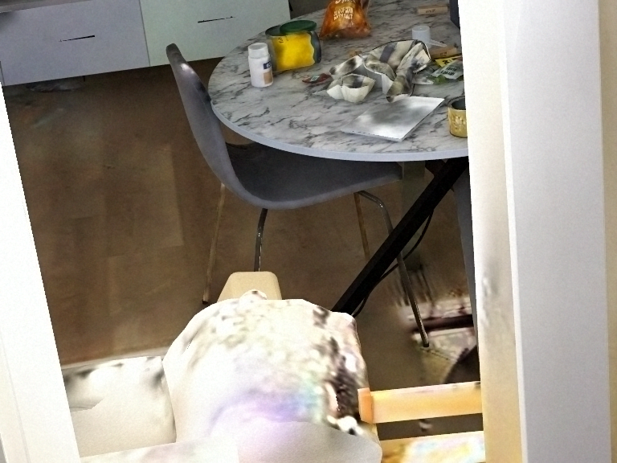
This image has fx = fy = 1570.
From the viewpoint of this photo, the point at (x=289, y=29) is 3.8 meters away.
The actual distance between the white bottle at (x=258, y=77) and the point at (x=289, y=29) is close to 0.2 meters.
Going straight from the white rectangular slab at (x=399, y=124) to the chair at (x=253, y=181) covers 0.7 meters.
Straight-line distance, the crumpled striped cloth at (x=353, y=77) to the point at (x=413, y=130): 0.3 meters.
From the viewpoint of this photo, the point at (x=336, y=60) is 3.8 meters away.
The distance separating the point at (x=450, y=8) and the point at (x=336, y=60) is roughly 0.4 meters.
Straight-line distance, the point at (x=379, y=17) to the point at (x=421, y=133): 0.8 meters.
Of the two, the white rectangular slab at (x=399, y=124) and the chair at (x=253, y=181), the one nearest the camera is the white rectangular slab.
